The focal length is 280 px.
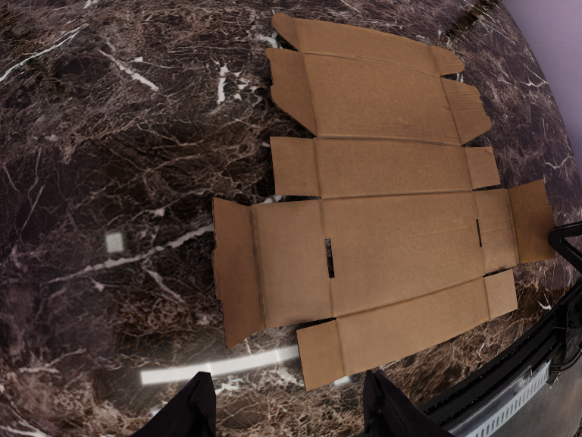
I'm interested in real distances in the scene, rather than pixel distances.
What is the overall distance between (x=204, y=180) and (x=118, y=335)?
0.131m

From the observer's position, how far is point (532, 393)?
258mm

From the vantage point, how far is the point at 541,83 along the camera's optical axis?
38.1cm

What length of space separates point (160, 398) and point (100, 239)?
12.6cm

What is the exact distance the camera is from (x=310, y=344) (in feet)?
0.603

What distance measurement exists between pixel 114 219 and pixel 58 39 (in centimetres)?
21.0

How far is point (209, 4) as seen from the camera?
219 mm

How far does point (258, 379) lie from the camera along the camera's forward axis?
0.186 metres

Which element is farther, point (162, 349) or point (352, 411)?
point (352, 411)

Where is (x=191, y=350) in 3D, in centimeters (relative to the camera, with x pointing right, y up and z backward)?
(-7.1, -9.3, -17.8)

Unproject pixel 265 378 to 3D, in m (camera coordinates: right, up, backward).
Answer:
(-0.019, -0.119, -0.188)

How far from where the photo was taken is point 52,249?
0.529 feet

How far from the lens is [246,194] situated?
204 mm

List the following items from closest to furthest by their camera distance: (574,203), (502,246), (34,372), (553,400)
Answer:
(34,372) < (502,246) < (553,400) < (574,203)

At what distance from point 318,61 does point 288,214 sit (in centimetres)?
14.8

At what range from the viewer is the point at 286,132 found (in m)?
0.218

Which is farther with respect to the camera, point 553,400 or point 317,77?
point 553,400
